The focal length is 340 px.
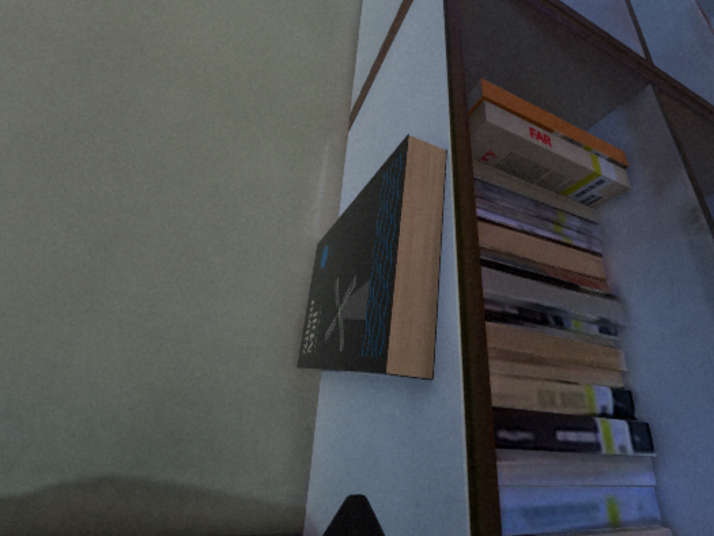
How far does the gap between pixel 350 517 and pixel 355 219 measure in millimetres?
216

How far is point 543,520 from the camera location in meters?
0.242

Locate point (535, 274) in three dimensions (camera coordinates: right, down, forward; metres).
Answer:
(0.174, 0.007, 0.325)

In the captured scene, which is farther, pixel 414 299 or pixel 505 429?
pixel 505 429

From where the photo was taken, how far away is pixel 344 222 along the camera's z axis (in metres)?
0.293

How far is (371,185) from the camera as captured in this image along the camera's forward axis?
0.244 meters

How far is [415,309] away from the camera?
0.568ft

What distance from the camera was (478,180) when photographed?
0.350 meters

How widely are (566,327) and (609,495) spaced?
146 millimetres

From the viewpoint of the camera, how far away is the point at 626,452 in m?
0.286

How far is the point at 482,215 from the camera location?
0.341m

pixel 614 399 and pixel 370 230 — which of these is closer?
pixel 370 230

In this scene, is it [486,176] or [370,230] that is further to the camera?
[486,176]

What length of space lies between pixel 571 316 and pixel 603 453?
0.124 m

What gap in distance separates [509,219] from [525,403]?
0.596 feet

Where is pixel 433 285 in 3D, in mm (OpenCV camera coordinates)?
(41, 10, 181)

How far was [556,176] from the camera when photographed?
1.236 ft
